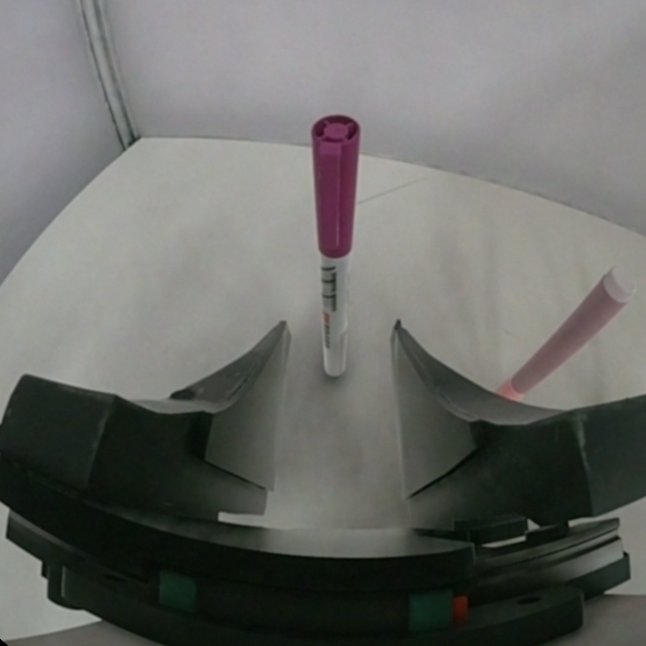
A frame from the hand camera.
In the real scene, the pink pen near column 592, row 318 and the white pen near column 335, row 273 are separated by 9 centimetres, point to point.
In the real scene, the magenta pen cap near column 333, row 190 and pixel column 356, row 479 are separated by 14 centimetres, point to point.
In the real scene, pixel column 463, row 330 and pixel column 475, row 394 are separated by 14 centimetres, point to point.
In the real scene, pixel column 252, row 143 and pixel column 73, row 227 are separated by 22 centimetres, point to point.
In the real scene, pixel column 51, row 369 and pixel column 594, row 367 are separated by 38 centimetres, point to point.
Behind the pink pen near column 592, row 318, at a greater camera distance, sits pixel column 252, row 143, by 25 centimetres.
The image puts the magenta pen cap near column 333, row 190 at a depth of 8 centimetres.
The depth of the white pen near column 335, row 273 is 11 centimetres.
